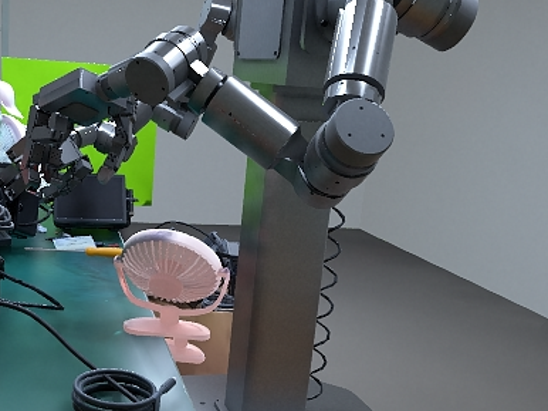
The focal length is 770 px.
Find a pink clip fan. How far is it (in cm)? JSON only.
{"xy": [188, 270], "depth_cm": 110.8}
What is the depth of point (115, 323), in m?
1.20
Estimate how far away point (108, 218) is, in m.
1.74
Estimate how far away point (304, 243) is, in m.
1.49
